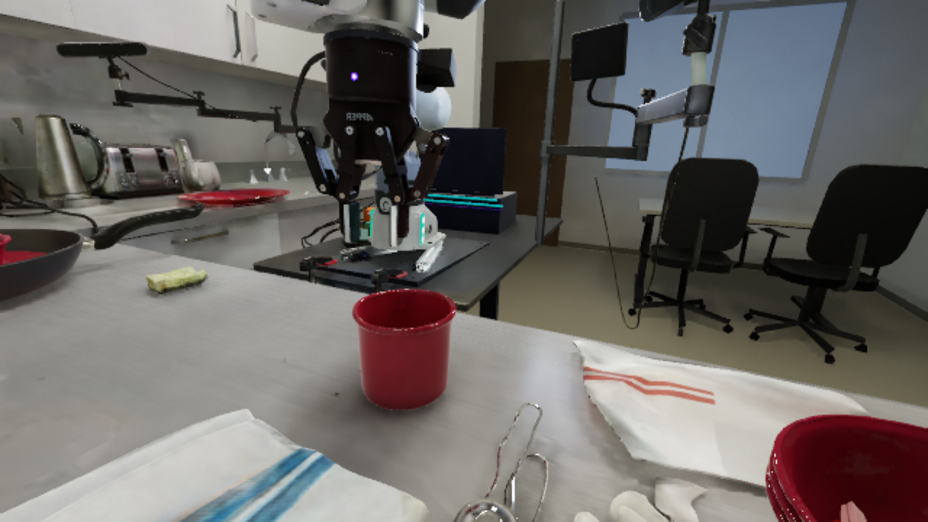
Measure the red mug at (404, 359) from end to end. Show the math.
Real size ≈ 11.4 cm
Endpoints: (404, 290), (404, 410)
Size in the image = 410 - 290 = 120 px
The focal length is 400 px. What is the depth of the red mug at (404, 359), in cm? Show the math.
Depth = focal length × real size / size in the image = 400 × 11.4 / 120 = 38.0 cm
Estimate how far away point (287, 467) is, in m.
0.222
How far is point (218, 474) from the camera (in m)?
0.210
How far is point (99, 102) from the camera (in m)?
1.473
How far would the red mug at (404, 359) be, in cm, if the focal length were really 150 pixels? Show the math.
Depth = focal length × real size / size in the image = 150 × 11.4 / 120 = 14.2 cm
